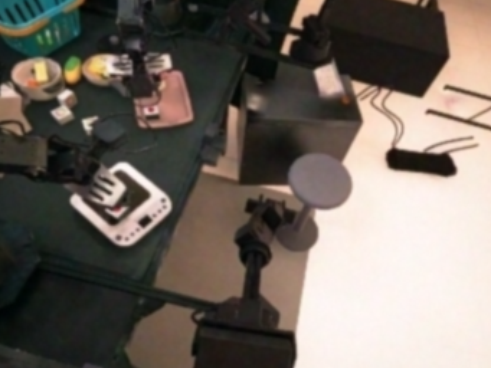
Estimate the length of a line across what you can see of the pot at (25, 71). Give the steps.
True span: about 12.4 cm
Edge pixels: (17, 85), (61, 73)
Span in the image = sqrt((61 - 17)^2 + (85 - 73)^2) = 46 px
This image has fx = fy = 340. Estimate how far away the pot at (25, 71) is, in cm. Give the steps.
Distance = focal length * true span / span in the image = 340 * 12.4 / 46 = 91.7 cm
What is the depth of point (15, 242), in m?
0.69
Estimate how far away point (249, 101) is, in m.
1.41
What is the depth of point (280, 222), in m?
0.59
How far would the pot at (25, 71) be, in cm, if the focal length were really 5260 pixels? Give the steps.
Distance = focal length * true span / span in the image = 5260 * 12.4 / 46 = 1417.9 cm
